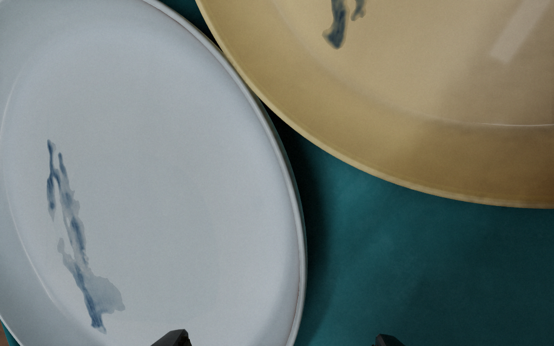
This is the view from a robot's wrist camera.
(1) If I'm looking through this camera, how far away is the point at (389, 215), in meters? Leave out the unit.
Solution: 0.141
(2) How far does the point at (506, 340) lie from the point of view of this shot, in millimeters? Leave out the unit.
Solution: 134
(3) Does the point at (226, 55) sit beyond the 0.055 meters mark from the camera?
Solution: Yes
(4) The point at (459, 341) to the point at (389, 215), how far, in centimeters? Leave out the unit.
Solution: 4.7
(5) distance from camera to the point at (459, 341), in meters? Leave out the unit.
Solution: 0.141
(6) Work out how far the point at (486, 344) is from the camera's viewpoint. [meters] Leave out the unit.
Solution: 0.137
